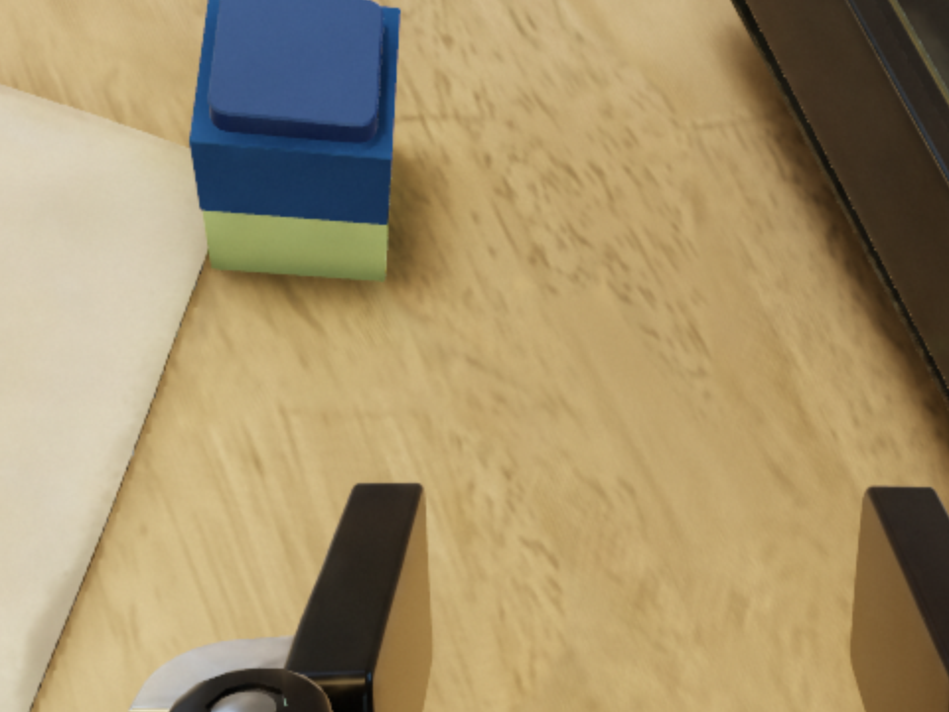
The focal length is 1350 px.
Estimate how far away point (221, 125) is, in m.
0.216
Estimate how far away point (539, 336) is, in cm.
25.6
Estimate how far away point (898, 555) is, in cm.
12.3
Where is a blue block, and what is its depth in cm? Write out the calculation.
Location: (275, 71)
Edge pixels: (195, 96), (394, 112)
Size in the image = sqrt((394 - 195)^2 + (112 - 96)^2) = 200 px
Physical size ≈ 3.2 cm
Distance = focal length * physical size / size in the image = 1350 * 3.2 / 200 = 21.6 cm
